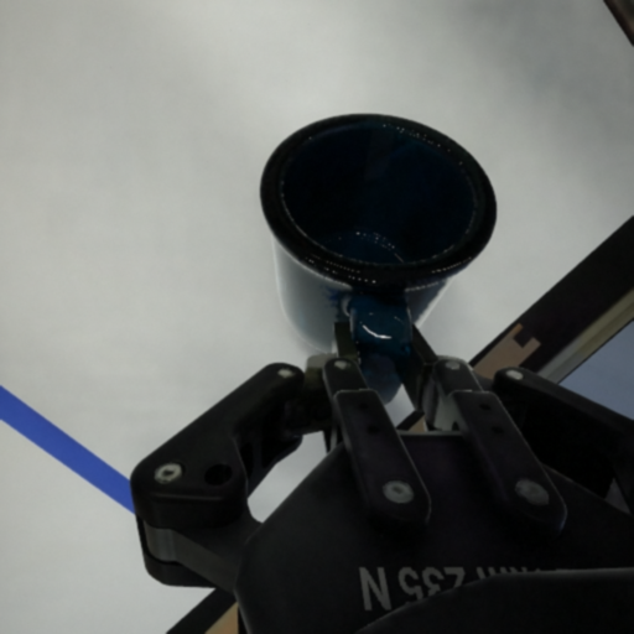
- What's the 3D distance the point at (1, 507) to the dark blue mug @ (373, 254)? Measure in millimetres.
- 368 millimetres
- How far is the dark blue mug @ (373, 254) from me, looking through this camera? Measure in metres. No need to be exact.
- 0.25 metres
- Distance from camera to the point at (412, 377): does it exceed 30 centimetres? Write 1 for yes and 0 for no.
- 0
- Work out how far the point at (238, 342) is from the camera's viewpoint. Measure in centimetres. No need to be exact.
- 29 centimetres
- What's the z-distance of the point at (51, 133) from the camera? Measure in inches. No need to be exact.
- 10 inches
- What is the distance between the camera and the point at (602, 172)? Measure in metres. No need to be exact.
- 0.28 metres
